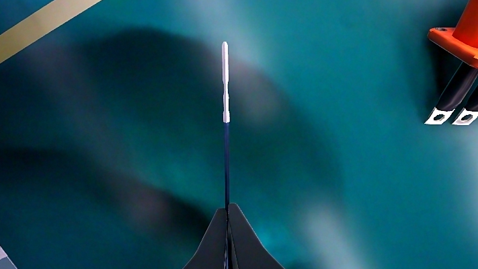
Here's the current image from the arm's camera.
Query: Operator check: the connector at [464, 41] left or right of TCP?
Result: right
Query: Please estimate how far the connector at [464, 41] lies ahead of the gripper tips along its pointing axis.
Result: 4 centimeters
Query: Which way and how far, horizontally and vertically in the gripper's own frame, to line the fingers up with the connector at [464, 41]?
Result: right by 9 centimeters, then up by 6 centimeters
